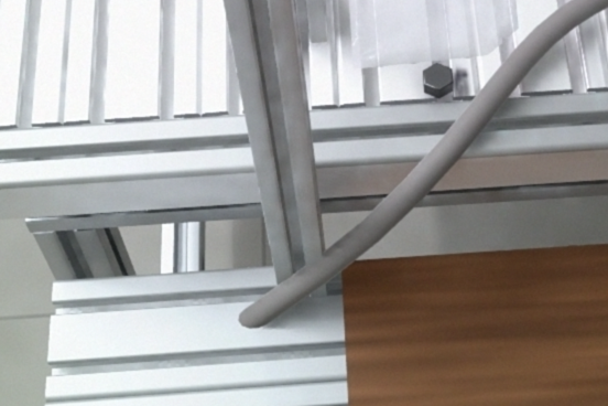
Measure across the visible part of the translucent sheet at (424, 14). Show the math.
Physical size: about 10.1 cm
Edge pixels: (350, 22), (516, 5)
Apparent size = sqrt((516 - 350)^2 + (22 - 5)^2) = 167 px
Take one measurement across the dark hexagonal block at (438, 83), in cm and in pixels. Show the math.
Physical size: about 2.1 cm
Edge pixels: (438, 63), (438, 99)
Apparent size = 99 - 63 = 36 px
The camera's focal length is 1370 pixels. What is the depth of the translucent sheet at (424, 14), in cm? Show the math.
Distance = focal length * physical size / apparent size = 1370 * 10.1 / 167 = 82.9 cm
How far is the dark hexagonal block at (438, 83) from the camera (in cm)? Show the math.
Distance = focal length * physical size / apparent size = 1370 * 2.1 / 36 = 79.9 cm
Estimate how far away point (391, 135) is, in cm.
80.6
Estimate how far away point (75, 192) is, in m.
0.787
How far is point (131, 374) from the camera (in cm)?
82.1
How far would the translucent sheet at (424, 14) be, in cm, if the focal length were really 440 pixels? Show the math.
Distance = focal length * physical size / apparent size = 440 * 10.1 / 167 = 26.6 cm
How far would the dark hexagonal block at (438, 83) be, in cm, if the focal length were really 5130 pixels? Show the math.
Distance = focal length * physical size / apparent size = 5130 * 2.1 / 36 = 299.2 cm
